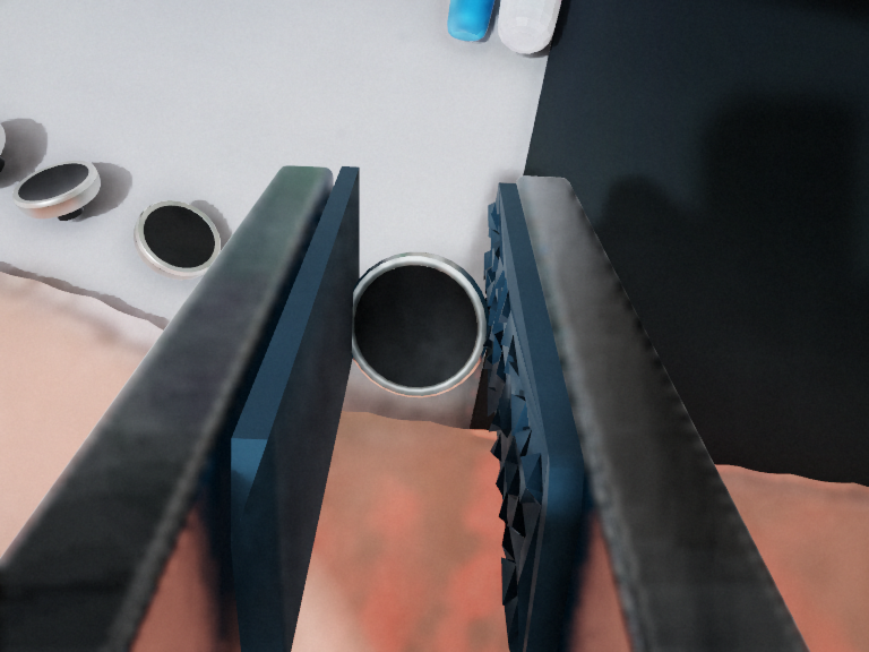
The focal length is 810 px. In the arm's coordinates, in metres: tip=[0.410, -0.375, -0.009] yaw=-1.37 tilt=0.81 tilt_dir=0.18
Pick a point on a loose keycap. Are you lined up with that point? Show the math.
Loose keycap: pixel (182, 229)
Spot straight below the gripper: (412, 389)
Gap right in the image: about -0.046 m
Gap up in the image: about 0.029 m
Image right, in the arm's axes = (cos(yaw), sin(yaw)) = (cos(-1.37), sin(-1.37)) = (0.199, -0.980)
Image up, in the arm's axes = (-sin(yaw), cos(yaw)) = (0.980, 0.199)
Move = gap right * image right + gap up * image up = -0.046 * (0.199, -0.980) + 0.029 * (0.980, 0.199) = (0.019, 0.051) m
New position = tip + move = (0.410, -0.375) + (0.019, 0.051) = (0.429, -0.324) m
Length of the move = sqrt(0.019^2 + 0.051^2) = 0.054 m
Lined up (within 0.02 m)? 0.054 >= 0.02, so no
